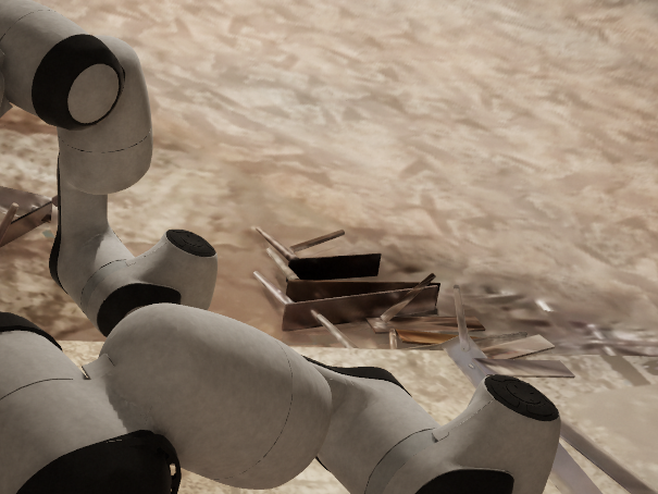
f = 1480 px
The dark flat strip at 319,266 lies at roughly 2.7 meters from the camera.
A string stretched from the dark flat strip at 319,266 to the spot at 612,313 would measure 0.6 meters.
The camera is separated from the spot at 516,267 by 3.0 meters.
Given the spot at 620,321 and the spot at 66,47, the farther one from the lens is the spot at 620,321.
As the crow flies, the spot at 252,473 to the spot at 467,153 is 2.4 meters.
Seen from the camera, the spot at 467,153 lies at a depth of 3.4 meters.
